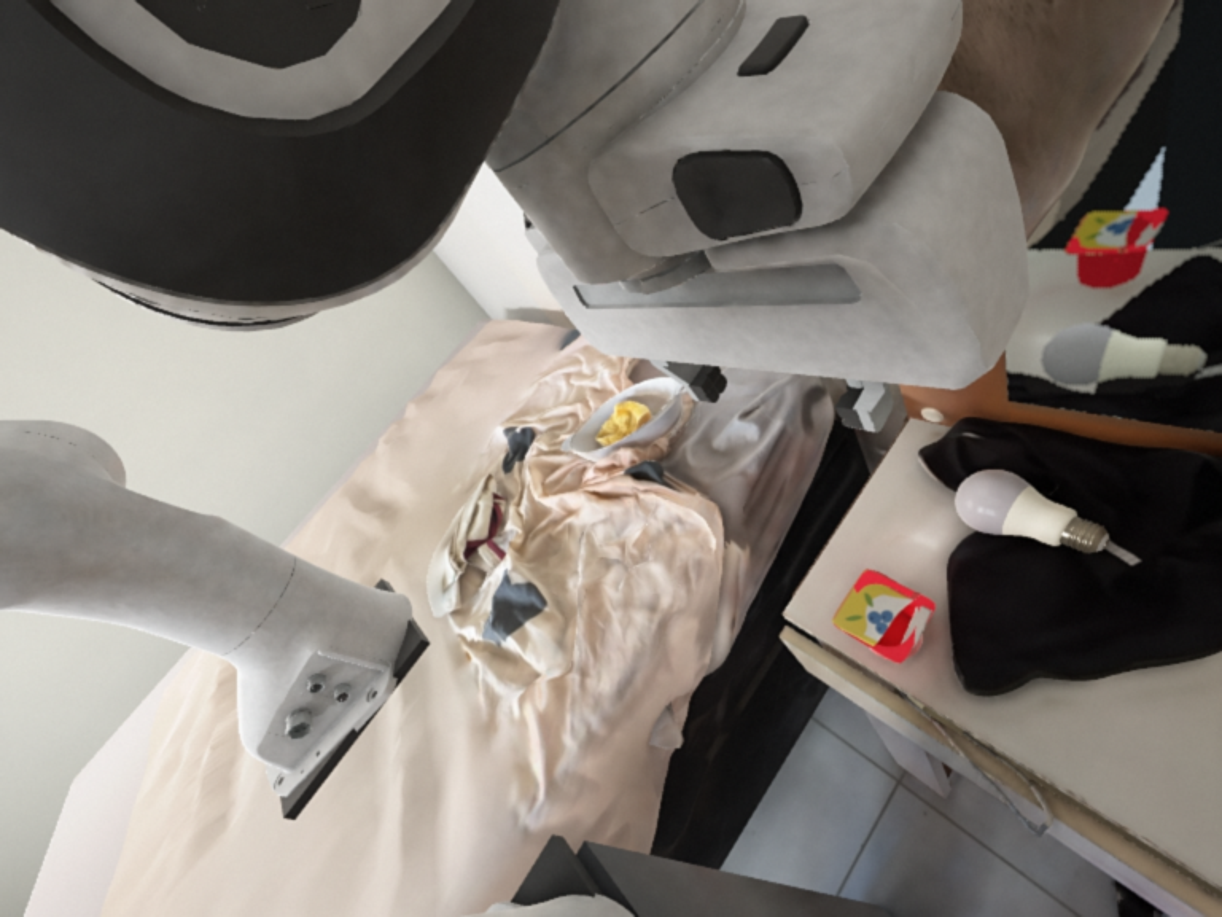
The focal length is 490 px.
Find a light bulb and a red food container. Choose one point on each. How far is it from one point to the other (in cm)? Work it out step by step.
Light bulb: pixel (979, 500), depth ~ 43.6 cm
Red food container: pixel (872, 616), depth ~ 43.2 cm
Gap in the image plane ~ 14.2 cm
Depth gap = 43.6 - 43.2 = 0.4 cm
Straight-line distance = sqrt(gap in the image plane**2 + depth gap**2) = sqrt(14.2**2 + 0.4**2) = 14.2 cm
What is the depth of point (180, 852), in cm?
85.3
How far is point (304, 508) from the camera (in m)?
1.81
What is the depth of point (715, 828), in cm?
90.6
